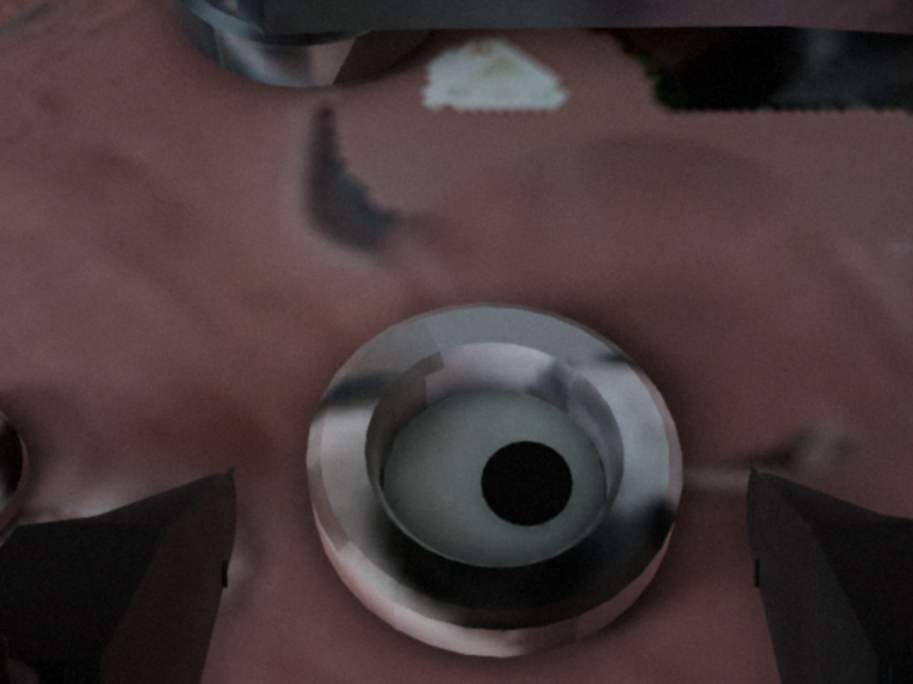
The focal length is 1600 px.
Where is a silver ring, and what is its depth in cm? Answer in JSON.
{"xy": [519, 461], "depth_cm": 17.5}
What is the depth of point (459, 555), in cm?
17.0
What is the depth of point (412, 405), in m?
0.18
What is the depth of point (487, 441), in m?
0.18
